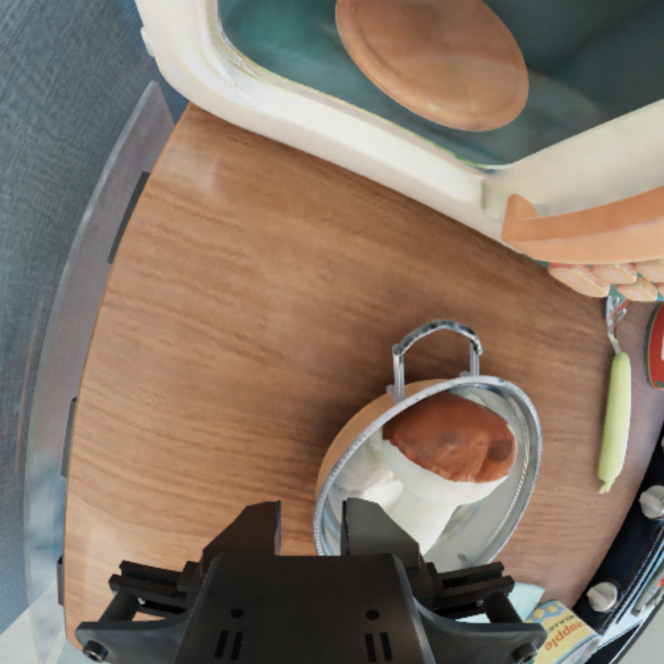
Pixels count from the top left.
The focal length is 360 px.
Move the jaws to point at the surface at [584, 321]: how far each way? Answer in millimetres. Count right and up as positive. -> (151, 64)
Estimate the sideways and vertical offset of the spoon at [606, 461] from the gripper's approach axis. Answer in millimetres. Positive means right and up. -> (185, -25)
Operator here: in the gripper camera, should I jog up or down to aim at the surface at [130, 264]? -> up
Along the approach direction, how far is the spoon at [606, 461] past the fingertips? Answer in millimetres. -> 52
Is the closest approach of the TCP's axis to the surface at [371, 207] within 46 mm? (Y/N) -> N.
